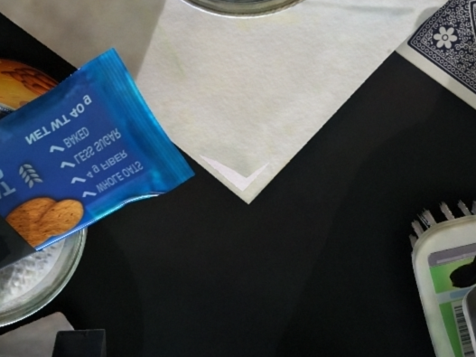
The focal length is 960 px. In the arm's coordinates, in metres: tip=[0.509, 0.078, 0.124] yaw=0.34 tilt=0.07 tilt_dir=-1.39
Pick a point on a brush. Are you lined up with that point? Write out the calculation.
Brush: pixel (468, 320)
Spot straight below the gripper: (257, 58)
Error right in the picture ≈ 0.071 m
Error up in the picture ≈ -0.084 m
Picture right, in the arm's axes = (cos(yaw), sin(yaw)) = (cos(0.34), sin(0.34)) = (0.943, 0.333)
Picture up, in the arm's axes = (-sin(yaw), cos(yaw)) = (-0.333, 0.943)
Move = error right × picture right + error up × picture up = 0.071 × (0.943, 0.333) + (-0.084) × (-0.333, 0.943) = (0.095, -0.056) m
Goal = tip + move = (0.509, 0.078) + (0.095, -0.056) = (0.604, 0.022) m
Distance to move = √(0.095² + (-0.056)²) = 0.110 m
Lined up (within 0.02 m)? 0.110 ≥ 0.02, so no
